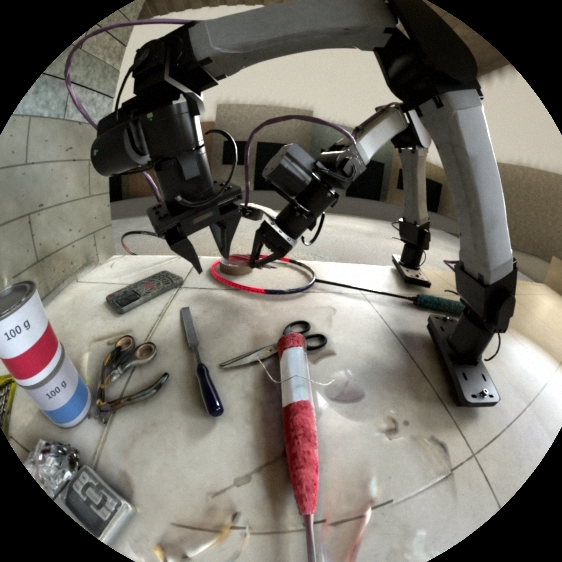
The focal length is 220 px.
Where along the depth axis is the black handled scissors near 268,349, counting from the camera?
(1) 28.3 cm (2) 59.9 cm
(1) 28.3 cm
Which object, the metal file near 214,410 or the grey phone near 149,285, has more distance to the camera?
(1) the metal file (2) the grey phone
(2) the grey phone
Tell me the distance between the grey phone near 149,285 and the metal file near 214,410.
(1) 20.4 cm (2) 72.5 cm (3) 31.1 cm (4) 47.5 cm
(3) 31.1 cm
